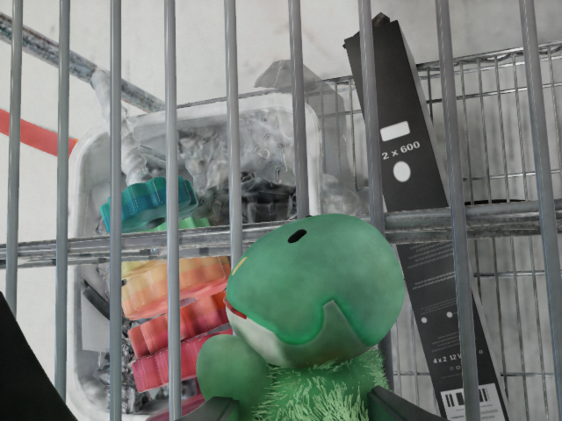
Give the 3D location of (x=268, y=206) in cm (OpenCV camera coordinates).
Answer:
(-1.4, -0.4, 65.9)

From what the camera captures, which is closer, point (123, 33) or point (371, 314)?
point (371, 314)

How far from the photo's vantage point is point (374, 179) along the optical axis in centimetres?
15.4

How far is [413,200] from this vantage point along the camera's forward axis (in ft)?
2.026

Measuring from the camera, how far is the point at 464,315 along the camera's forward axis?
0.142 m

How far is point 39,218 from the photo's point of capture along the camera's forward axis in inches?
43.35

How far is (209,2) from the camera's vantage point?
1030 millimetres

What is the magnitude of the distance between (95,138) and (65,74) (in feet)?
1.865

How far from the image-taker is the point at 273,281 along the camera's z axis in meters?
0.104

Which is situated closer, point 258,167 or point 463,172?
point 258,167

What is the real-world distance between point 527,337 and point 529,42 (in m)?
0.727

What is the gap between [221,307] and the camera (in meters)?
0.588

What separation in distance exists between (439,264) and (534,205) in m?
0.472

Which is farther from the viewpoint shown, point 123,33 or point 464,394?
point 123,33

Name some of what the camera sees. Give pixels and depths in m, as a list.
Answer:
- green toy (279, 352): 0.106 m

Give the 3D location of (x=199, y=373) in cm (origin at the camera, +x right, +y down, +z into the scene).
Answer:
(-1.5, 3.0, 11.0)

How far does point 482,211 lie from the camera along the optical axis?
0.481ft

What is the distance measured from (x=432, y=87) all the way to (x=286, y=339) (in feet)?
2.714
